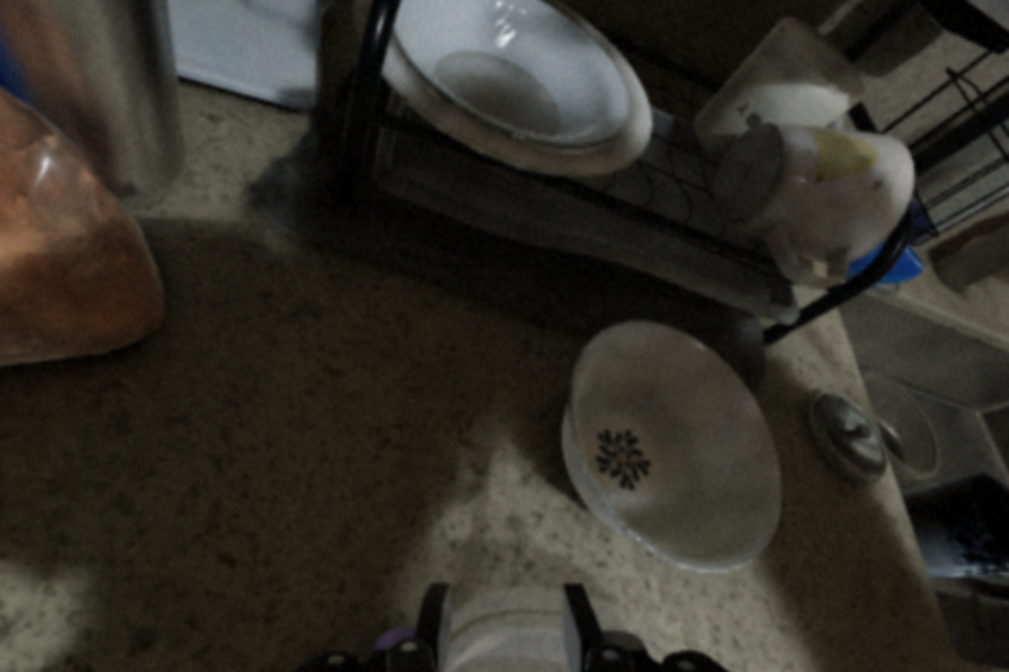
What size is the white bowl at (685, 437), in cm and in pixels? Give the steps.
Actual size ≈ 14.7 cm
Edge pixels: (570, 377), (779, 517)
Size in the image = √((779 − 570)² + (517 − 377)²) = 252 px
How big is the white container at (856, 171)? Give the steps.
Actual size ≈ 13.1 cm
Edge pixels: (752, 127), (881, 243)
Size in the image = √((881 − 752)² + (243 − 127)²) = 173 px
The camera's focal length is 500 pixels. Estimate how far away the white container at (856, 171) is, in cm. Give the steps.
Depth = focal length × actual size ÷ size in the image = 500 × 13.1 ÷ 173 = 37.9 cm
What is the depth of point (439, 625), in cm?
15.3
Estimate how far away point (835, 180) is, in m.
0.362
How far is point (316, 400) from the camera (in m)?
0.289
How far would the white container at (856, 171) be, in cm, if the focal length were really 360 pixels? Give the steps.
Depth = focal length × actual size ÷ size in the image = 360 × 13.1 ÷ 173 = 27.3 cm
